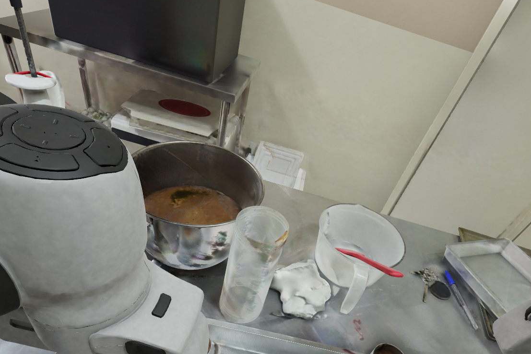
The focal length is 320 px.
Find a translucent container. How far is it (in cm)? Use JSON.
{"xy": [260, 227], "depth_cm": 50.2}
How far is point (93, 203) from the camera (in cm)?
17.1
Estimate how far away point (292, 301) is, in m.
0.580
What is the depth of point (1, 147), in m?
0.151
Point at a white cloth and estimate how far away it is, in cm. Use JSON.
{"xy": [293, 285], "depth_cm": 60.2}
